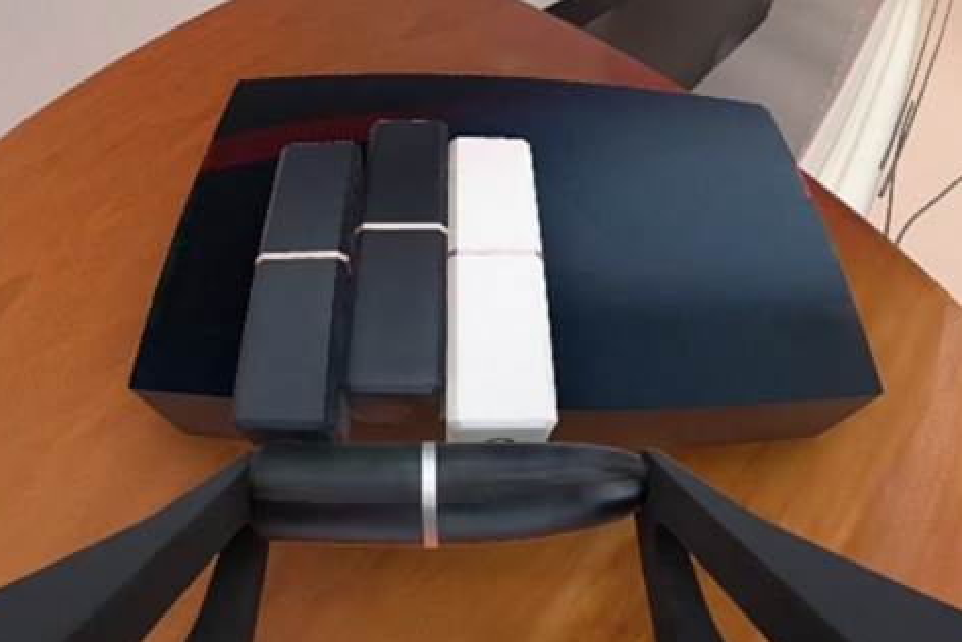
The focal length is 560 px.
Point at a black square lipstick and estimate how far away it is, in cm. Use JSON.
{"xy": [396, 190], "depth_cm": 12.7}
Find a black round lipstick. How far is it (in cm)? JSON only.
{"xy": [367, 500], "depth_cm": 9.1}
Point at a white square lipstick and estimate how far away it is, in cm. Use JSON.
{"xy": [486, 304], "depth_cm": 11.1}
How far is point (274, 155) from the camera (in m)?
0.161
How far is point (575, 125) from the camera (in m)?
0.172
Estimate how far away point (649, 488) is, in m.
0.098
